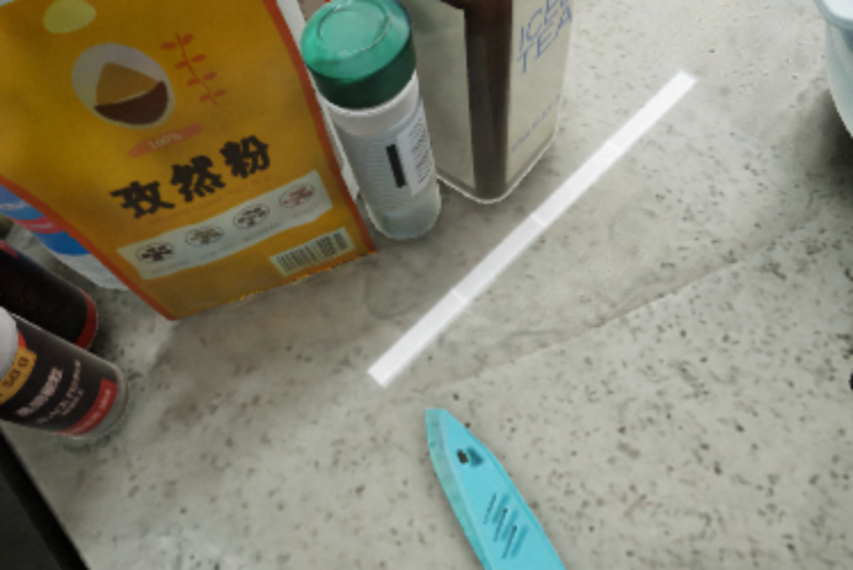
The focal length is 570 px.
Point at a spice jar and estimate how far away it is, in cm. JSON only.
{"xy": [46, 376], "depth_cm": 24.6}
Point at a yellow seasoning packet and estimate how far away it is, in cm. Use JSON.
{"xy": [69, 95], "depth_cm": 18.5}
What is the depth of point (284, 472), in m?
0.278
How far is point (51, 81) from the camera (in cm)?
18.0
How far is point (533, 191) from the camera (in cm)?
30.4
